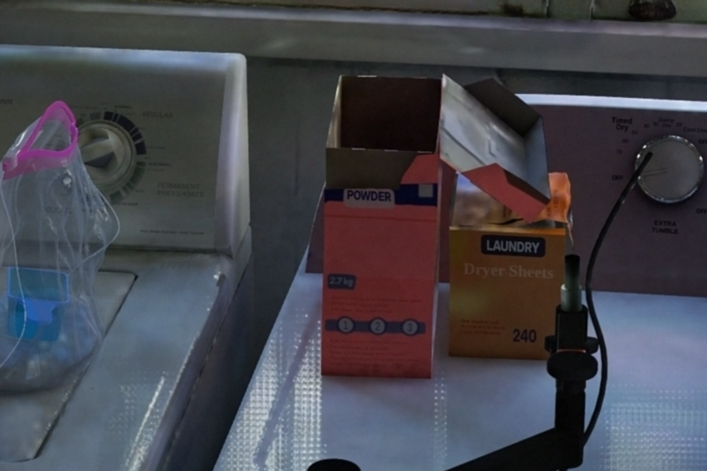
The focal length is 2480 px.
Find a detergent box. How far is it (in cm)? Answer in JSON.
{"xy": [389, 145], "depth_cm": 240.8}
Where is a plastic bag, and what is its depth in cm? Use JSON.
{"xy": [48, 239], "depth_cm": 220.5}
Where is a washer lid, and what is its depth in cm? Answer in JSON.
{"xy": [28, 408], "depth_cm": 217.5}
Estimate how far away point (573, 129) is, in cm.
248.1
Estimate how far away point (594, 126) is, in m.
2.48
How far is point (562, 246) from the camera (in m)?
2.26
